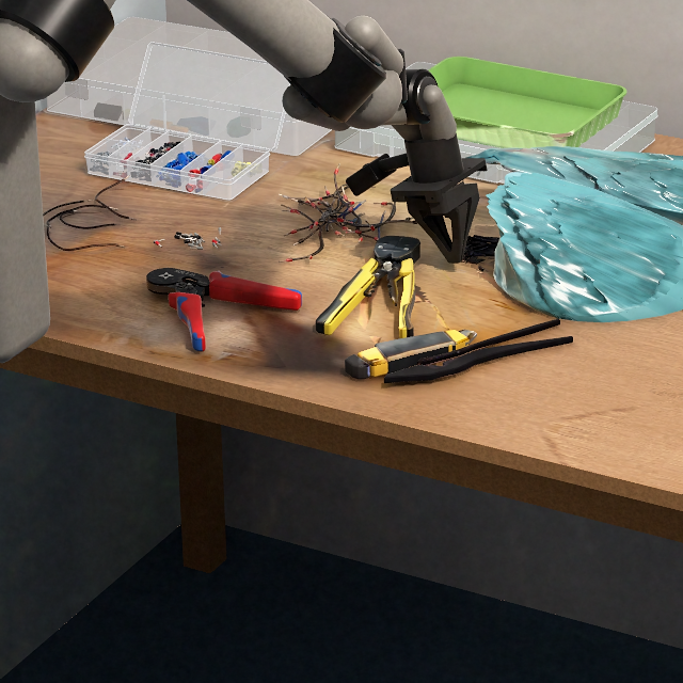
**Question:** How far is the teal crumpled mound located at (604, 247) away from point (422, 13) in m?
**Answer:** approximately 0.66 metres

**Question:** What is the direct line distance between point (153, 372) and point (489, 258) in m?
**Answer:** approximately 0.43 metres

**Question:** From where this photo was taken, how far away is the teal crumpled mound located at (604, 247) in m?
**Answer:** approximately 2.87 metres

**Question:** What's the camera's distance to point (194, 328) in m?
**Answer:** approximately 2.78 metres

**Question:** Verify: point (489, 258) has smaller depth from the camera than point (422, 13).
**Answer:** yes

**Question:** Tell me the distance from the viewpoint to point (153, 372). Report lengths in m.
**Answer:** approximately 2.76 metres

